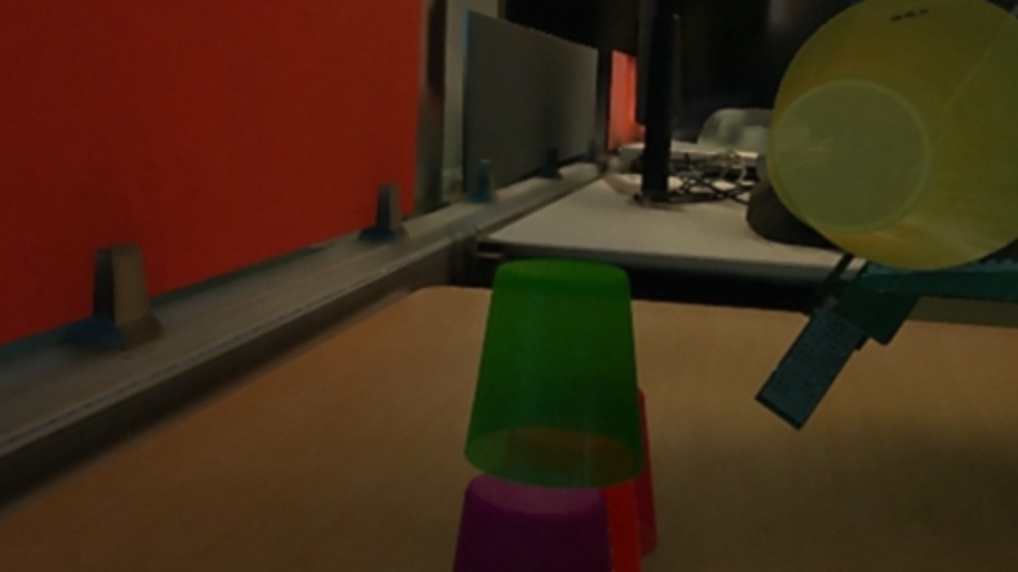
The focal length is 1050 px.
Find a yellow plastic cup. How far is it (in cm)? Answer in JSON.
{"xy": [852, 147], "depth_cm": 36.9}
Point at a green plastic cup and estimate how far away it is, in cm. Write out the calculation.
Pixel: (589, 431)
Opposite edges: (554, 257), (554, 488)
Apparent span = 488 - 257 = 231 px
True span ~ 10.0 cm
Depth = focal length * true span / apparent span = 1050 * 10.0 / 231 = 45.5 cm
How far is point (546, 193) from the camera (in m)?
2.28
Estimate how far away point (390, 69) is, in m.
1.36
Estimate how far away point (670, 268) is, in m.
1.53
